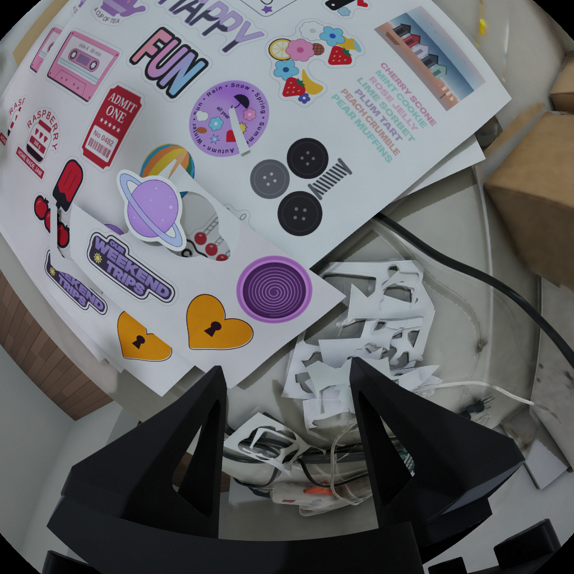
the white glue gun located at (x=299, y=494) observed depth - 24.9 centimetres
depth to the purple planet sticker located at (x=153, y=209) - 11.1 centimetres
camera range to the spot at pixel (x=191, y=41) - 7.8 centimetres
point-to-point distance the purple planet sticker located at (x=153, y=209)–the spot at pixel (x=191, y=41) - 8.7 centimetres
distance camera to the spot at pixel (x=344, y=271) - 13.7 centimetres
the white glue gun located at (x=299, y=494) / the spot at pixel (x=344, y=271) distance - 28.6 centimetres
the spot at pixel (x=225, y=358) camera distance - 14.8 centimetres
